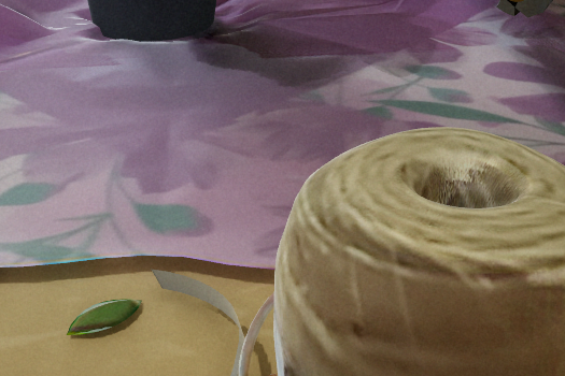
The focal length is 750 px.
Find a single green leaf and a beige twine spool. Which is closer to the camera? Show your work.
Single green leaf: pixel (87, 322), depth: about 28.6 cm
Beige twine spool: pixel (405, 291), depth: about 17.4 cm
Depths: 17.4 < 28.6
Closer: beige twine spool
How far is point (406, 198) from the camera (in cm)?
18.9
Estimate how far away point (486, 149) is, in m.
0.213
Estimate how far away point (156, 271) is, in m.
0.299
